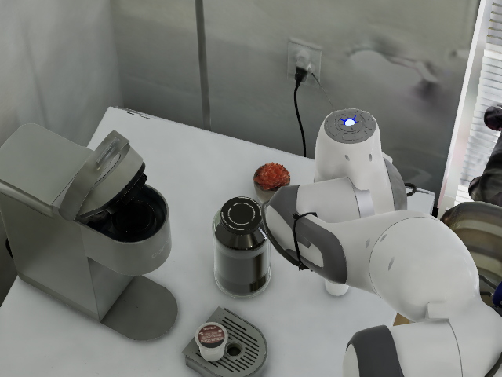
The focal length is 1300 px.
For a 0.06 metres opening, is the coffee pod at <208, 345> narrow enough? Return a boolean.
true

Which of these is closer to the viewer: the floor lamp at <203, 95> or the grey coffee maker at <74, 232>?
the grey coffee maker

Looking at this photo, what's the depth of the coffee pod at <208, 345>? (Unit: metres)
1.96 metres

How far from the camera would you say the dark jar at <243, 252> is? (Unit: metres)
1.97 metres

